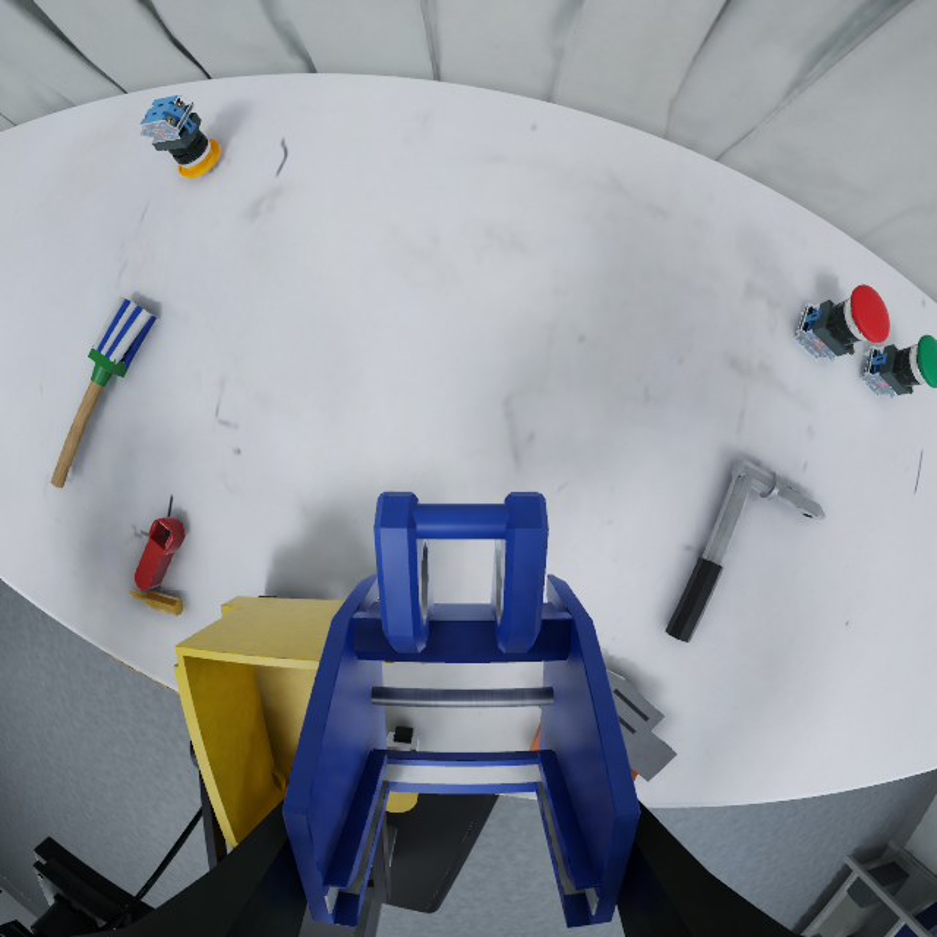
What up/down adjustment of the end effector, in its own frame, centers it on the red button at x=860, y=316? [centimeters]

12.8 cm up

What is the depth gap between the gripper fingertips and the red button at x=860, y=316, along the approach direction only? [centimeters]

about 16.7 cm

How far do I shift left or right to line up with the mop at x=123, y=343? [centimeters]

24.9 cm left

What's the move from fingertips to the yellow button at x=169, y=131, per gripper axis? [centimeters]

21.4 cm left / 26.3 cm up / 22.0 cm forward

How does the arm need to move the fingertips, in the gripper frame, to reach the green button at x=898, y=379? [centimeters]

34.2 cm right / 9.0 cm up / 19.5 cm forward

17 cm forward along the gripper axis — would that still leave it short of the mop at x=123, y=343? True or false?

true

